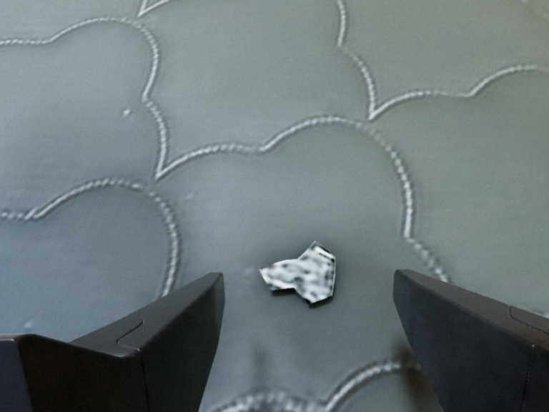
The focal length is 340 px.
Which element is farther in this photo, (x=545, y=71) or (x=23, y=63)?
(x=23, y=63)

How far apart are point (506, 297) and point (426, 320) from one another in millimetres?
83

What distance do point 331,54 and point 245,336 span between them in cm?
15.6

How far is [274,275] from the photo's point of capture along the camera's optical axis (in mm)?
146

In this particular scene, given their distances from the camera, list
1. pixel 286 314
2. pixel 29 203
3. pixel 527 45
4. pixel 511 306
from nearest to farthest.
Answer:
pixel 511 306 → pixel 286 314 → pixel 29 203 → pixel 527 45

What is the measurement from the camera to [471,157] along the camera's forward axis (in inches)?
6.57

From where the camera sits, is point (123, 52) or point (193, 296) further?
point (123, 52)

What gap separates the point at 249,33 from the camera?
20.3cm

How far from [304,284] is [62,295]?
108 mm

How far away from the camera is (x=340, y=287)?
14.8 cm

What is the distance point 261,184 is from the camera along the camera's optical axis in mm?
167

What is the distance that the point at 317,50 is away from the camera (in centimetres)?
19.6

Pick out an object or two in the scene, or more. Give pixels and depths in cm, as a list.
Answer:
- small crumpled scrap [310,280]: 14.2 cm

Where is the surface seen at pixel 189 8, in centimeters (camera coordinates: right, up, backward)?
(-5.3, 12.4, -21.5)

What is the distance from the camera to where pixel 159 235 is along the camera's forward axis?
0.161m

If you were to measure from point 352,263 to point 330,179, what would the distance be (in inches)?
1.63

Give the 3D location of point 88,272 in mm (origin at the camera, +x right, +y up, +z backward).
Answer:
(-84, -30, -156)

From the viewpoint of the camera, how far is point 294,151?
17.3 cm
